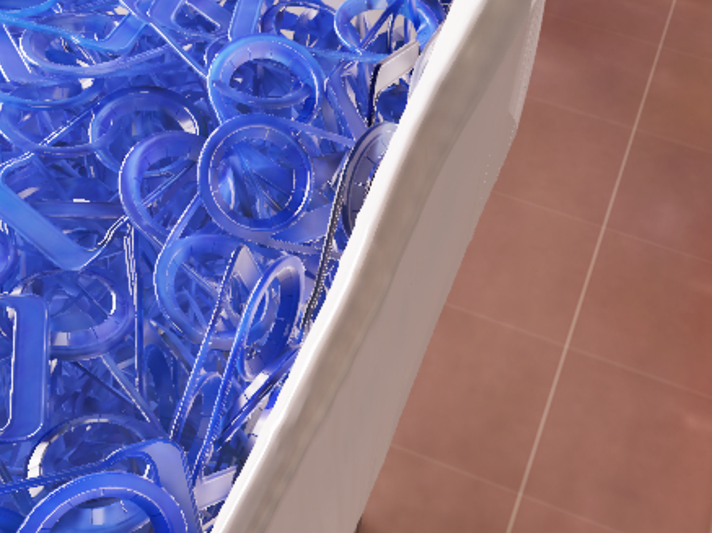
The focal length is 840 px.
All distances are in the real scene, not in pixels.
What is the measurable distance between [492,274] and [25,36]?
3.974ft

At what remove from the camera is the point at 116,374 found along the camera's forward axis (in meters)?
0.38

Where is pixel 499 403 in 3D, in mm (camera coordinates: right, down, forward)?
(247, 235, 1424)

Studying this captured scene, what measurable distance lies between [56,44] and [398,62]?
0.754ft

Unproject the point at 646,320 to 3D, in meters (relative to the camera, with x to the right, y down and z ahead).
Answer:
(0.537, 0.100, 1.536)

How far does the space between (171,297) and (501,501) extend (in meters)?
1.04

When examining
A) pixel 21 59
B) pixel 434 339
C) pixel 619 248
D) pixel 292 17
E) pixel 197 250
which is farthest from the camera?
pixel 619 248

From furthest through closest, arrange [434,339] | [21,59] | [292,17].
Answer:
[434,339] → [292,17] → [21,59]

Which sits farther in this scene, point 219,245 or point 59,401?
point 219,245

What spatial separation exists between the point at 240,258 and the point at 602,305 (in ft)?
4.18

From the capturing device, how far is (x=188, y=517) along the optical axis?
0.34 meters

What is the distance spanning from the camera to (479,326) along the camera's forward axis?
1.52 metres

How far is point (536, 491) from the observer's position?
1331 mm

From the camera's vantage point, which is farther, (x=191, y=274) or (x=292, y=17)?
(x=292, y=17)

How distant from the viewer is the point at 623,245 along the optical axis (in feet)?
5.38

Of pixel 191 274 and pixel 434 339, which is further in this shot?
pixel 434 339

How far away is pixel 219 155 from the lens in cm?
42.6

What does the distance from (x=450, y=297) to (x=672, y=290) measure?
42.6cm

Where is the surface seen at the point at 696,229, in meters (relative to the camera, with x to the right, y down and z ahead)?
(0.684, -0.075, 1.671)

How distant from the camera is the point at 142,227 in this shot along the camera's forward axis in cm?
41.7

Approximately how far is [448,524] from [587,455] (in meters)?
0.27

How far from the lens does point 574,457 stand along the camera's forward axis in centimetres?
136.9

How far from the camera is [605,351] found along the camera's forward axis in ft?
4.90
